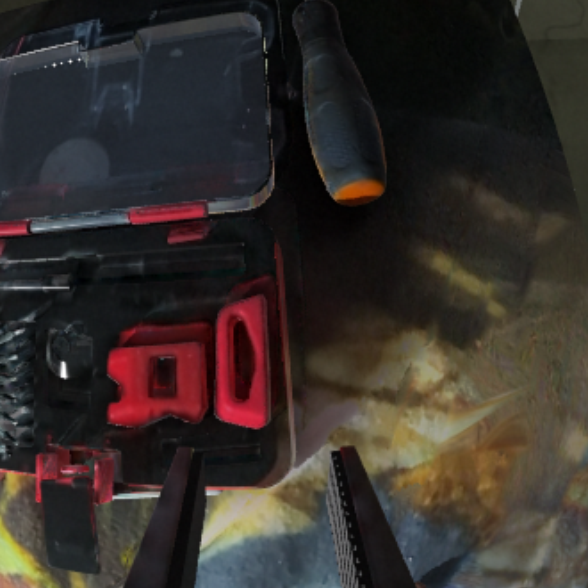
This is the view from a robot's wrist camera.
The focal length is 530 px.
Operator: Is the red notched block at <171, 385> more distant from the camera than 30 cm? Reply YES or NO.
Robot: NO
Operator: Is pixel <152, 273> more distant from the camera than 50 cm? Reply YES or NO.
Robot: NO
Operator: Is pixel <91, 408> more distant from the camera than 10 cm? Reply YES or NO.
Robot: YES
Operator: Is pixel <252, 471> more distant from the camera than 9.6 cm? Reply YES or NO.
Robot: YES
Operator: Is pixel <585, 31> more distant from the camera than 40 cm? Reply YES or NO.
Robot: YES
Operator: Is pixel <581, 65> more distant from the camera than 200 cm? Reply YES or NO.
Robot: NO
